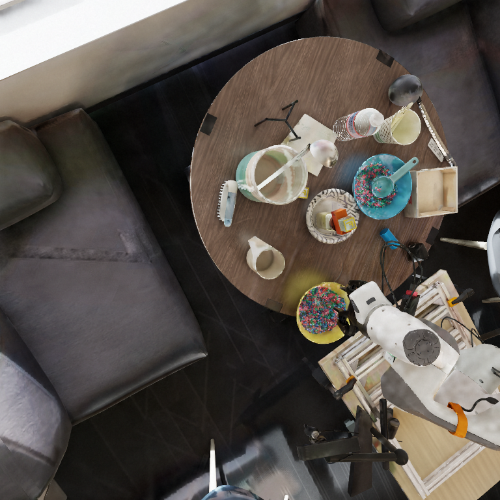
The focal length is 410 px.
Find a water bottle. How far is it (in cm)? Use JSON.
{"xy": [342, 132], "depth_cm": 104.6}
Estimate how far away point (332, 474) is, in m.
2.529
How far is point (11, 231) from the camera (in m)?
1.563
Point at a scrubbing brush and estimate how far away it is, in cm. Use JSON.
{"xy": [228, 187], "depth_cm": 104.7}
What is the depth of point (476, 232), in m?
2.479
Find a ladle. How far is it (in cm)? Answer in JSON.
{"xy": [327, 148], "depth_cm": 83.5}
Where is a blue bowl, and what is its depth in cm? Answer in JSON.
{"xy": [393, 166], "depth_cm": 112.8}
